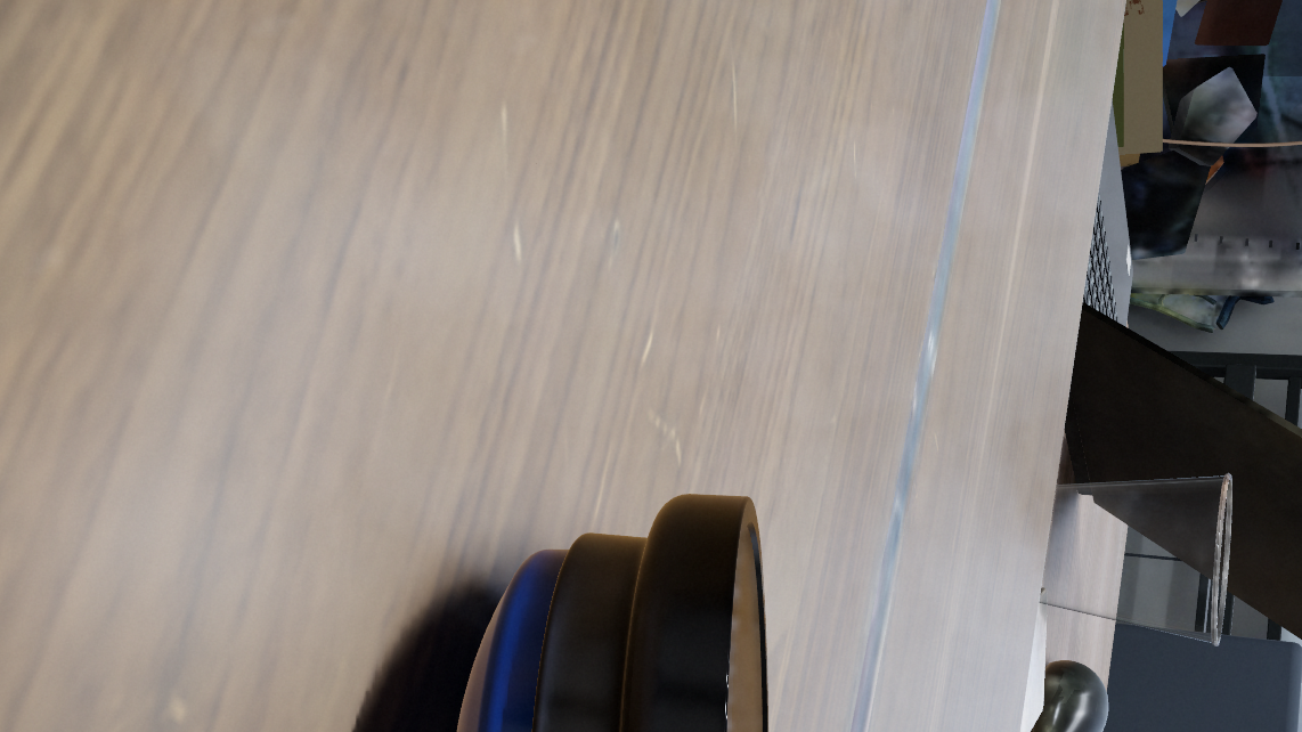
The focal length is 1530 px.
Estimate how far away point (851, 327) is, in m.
0.40
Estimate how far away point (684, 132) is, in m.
0.29
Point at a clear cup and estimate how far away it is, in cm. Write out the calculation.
Location: (1150, 558)
Edges: (1129, 623), (1149, 480)
Size in pixels = √((1149 - 1129)² + (623 - 480)²) = 144 px
True size ≈ 7.7 cm
Depth = focal length · true size / size in pixels = 1530 · 7.7 / 144 = 81.8 cm
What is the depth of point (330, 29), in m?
0.18
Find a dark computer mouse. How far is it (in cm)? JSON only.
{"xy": [1087, 709], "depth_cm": 104.5}
